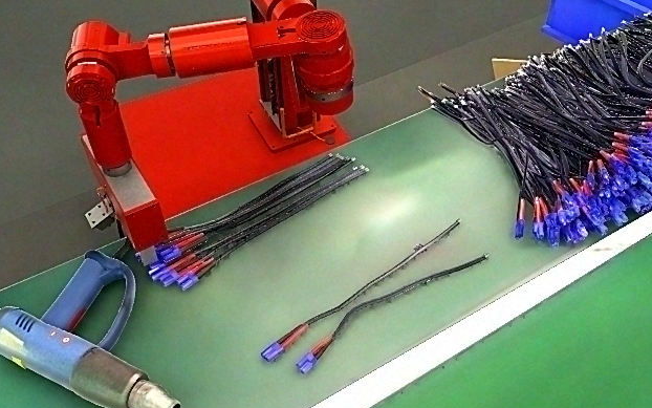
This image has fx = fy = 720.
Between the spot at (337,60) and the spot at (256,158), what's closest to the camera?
the spot at (337,60)

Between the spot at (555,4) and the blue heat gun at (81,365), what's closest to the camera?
the blue heat gun at (81,365)

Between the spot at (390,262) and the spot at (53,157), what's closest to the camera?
the spot at (390,262)

